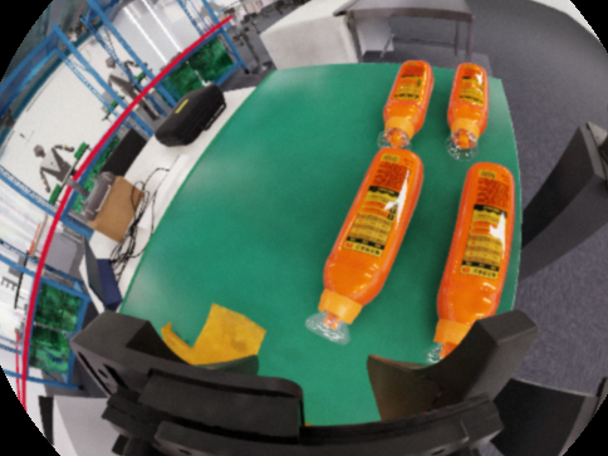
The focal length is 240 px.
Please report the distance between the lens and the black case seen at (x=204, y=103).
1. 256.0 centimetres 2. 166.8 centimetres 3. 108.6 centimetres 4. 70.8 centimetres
4. 70.8 centimetres
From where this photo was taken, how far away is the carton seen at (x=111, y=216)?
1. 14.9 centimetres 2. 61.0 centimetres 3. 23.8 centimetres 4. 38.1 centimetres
2. 61.0 centimetres
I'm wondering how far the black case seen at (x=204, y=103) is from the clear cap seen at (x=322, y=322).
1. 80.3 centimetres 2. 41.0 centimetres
1. 80.3 centimetres
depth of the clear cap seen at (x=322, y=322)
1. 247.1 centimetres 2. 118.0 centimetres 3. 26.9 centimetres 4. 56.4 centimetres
3. 26.9 centimetres
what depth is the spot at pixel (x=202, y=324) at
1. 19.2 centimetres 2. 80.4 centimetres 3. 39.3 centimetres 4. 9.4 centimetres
3. 39.3 centimetres
